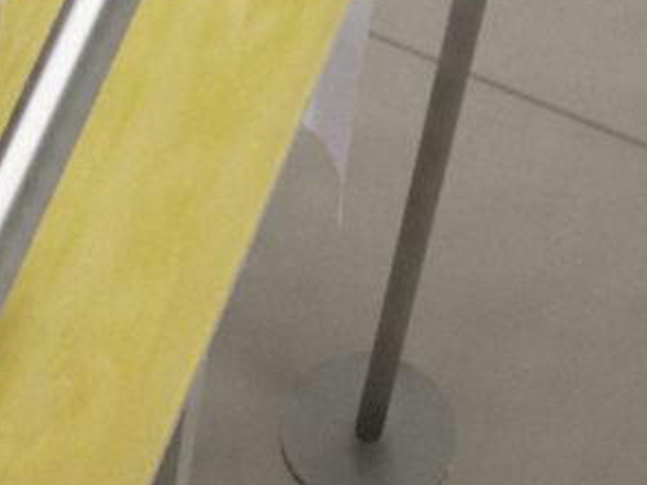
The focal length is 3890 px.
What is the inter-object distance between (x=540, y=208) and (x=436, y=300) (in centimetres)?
12.6

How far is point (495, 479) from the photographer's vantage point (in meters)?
3.066

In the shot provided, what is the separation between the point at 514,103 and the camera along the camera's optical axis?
3.242 metres

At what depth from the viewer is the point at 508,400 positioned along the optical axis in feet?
10.176

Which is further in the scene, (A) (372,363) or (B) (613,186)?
(B) (613,186)

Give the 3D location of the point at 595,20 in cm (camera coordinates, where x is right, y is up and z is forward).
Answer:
(23.0, 18.7, 329.1)

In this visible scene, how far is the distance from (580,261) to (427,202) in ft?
1.512

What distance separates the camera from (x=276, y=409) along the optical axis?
3.077 meters

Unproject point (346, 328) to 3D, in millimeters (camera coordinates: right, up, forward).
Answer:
(18, -69, 3120)

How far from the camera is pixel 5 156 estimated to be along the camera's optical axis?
106.3cm

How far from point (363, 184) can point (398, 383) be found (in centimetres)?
19.1

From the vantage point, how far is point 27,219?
1056 millimetres

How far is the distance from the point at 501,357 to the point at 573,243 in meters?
0.125

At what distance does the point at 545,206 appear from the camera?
319.5cm

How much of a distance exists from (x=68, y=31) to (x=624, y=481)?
2.030m

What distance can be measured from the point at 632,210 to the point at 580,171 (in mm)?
55

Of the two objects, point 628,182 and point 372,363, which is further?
point 628,182

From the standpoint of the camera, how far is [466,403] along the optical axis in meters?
3.097

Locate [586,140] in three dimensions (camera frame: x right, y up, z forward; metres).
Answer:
(0.218, 0.084, 3.231)

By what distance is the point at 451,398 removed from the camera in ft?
10.163
